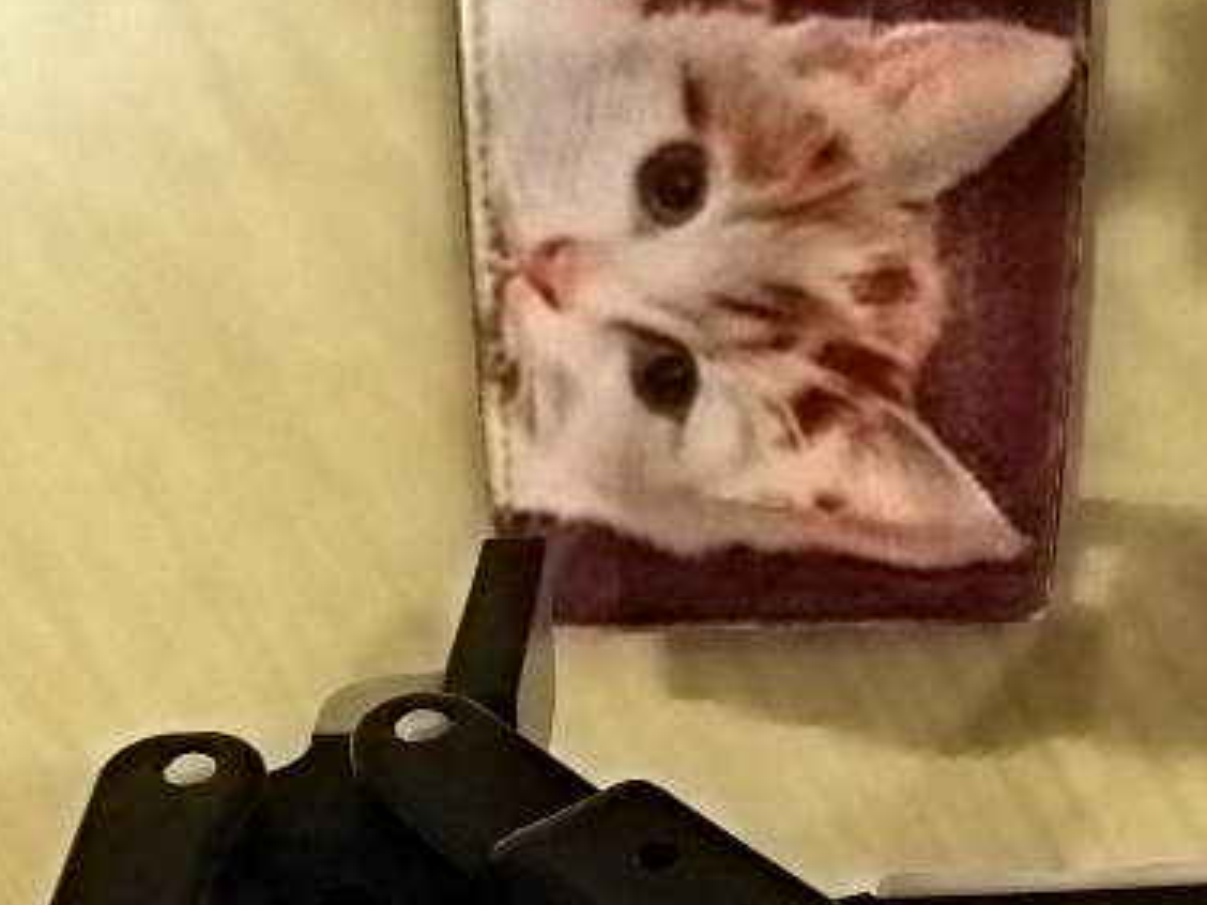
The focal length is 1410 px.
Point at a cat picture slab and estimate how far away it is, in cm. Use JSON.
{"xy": [746, 312], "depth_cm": 16.8}
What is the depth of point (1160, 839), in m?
0.216
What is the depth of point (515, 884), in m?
0.095
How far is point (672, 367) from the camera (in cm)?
17.1
